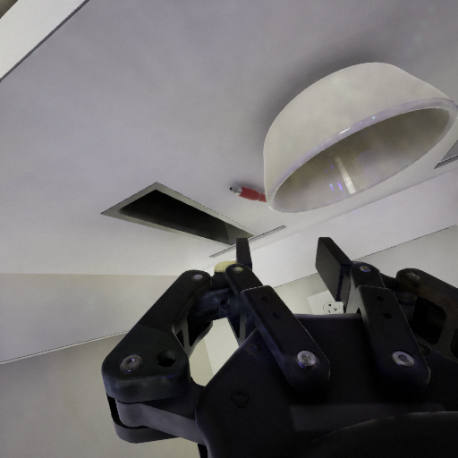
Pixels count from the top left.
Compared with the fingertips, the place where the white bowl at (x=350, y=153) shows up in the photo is higher.
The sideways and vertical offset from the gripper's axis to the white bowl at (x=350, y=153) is 7.8 cm to the right and 5.0 cm up.
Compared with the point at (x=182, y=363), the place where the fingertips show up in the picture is higher.
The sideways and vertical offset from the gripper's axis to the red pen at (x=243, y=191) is 1.7 cm to the left and 0.6 cm up.
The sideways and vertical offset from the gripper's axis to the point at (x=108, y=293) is 23.7 cm to the left and 19.3 cm down.
